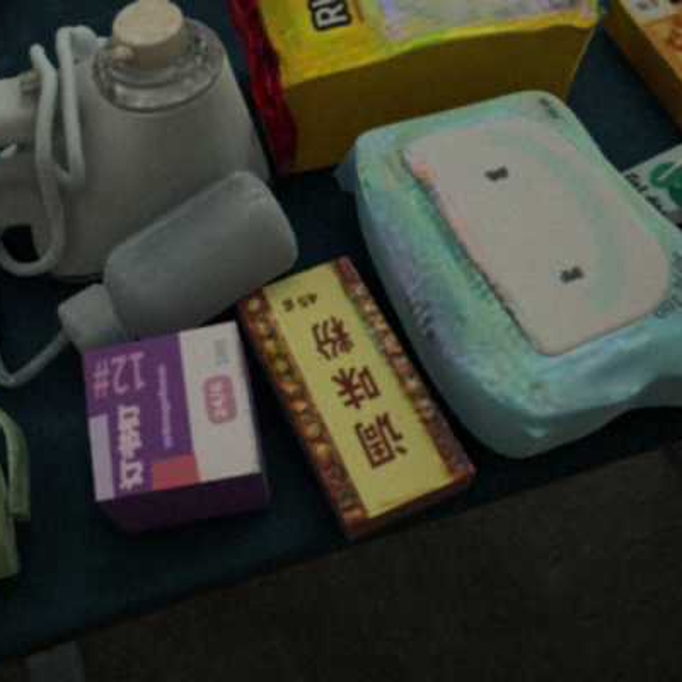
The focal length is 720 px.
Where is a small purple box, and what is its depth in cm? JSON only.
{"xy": [184, 469], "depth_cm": 27.4}
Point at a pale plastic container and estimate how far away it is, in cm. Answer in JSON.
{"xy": [183, 256], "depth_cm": 31.6}
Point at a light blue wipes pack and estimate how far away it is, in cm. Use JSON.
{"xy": [597, 333], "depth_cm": 27.2}
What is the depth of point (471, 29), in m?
0.341
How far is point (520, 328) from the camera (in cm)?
27.6
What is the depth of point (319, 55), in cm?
34.3
